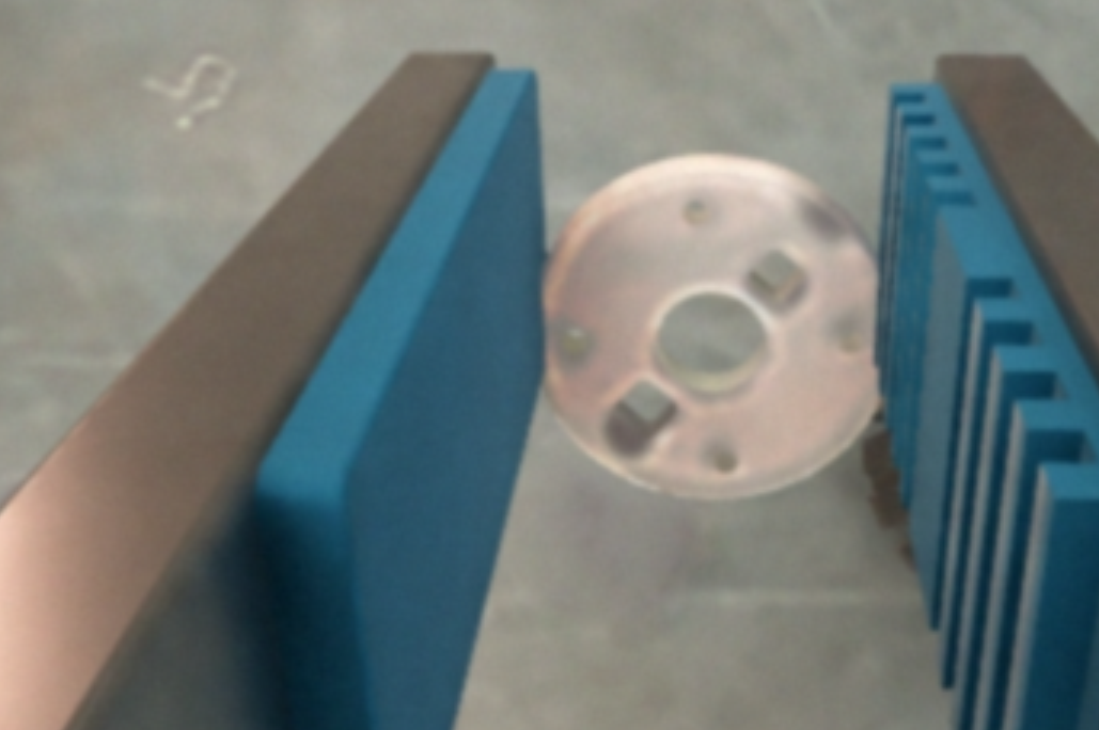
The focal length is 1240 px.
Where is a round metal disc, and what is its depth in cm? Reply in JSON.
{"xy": [613, 235], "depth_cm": 8.4}
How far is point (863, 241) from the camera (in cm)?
8.4
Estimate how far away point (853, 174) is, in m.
0.223
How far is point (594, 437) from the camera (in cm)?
9.0
